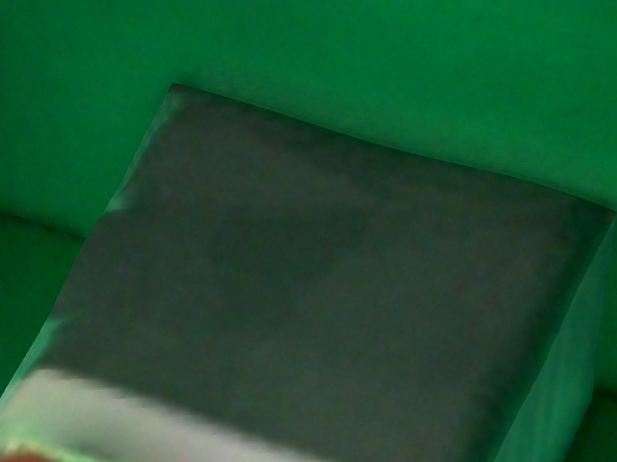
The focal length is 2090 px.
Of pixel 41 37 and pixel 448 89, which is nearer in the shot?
pixel 448 89

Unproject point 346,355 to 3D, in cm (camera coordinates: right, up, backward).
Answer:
(1.4, -4.7, -79.0)

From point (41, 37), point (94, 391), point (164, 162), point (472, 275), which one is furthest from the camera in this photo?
point (41, 37)

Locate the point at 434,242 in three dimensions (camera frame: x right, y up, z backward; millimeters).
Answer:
(51, -5, -842)

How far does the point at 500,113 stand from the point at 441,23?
4.7cm

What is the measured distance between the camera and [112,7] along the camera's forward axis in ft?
3.096

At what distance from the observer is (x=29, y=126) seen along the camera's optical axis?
1005 mm

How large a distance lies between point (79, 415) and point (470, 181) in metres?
0.207

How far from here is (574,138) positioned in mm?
883

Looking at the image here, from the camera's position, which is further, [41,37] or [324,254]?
[41,37]

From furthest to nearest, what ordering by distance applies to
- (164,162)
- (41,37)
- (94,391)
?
1. (41,37)
2. (164,162)
3. (94,391)

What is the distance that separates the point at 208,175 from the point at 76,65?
0.125 meters

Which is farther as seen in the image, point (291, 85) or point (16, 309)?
point (16, 309)

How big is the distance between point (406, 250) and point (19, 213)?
27.2 centimetres

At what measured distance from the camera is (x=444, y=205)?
862 mm

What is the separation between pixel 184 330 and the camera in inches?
31.46

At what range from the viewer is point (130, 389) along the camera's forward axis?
0.773 m

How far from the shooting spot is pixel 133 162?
895 mm

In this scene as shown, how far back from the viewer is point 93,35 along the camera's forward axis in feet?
3.141

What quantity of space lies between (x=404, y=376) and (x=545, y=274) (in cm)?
8.7

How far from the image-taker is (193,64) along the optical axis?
3.092 ft

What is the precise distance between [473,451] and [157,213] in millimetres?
178

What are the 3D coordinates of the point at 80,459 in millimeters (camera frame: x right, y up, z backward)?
(-81, -81, -744)
